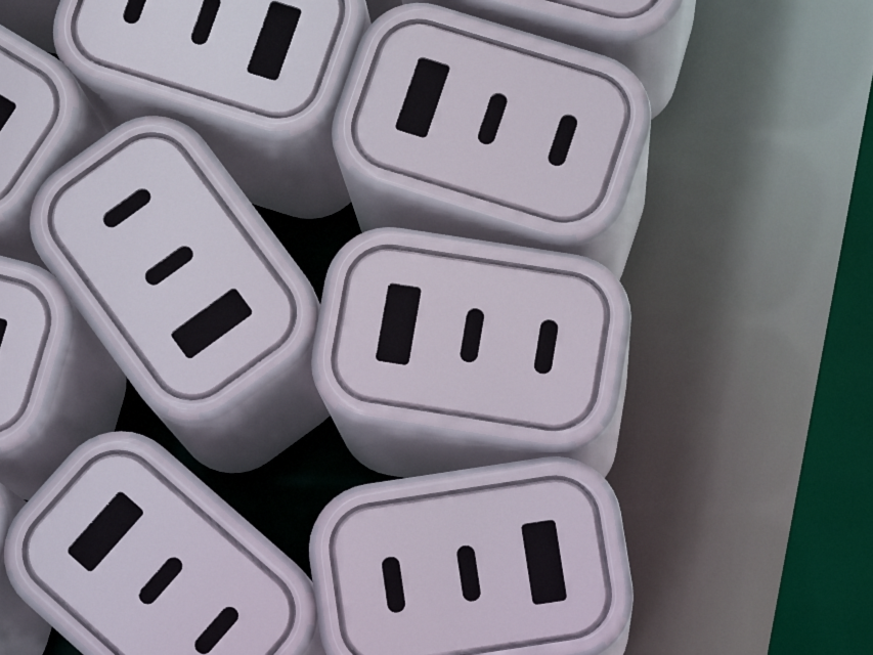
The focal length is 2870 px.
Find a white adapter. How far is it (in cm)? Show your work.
Pixel: (508, 318)
Endpoints: (314, 339), (626, 386)
Span in pixels = sqrt((626 - 314)^2 + (386 - 339)^2) = 316 px
Physical span: about 4.5 cm
Distance from the camera = focal length * physical span / span in pixels = 2870 * 4.5 / 316 = 40.9 cm
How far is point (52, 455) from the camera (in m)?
0.428
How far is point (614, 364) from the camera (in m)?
0.408
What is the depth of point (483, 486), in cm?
40.6
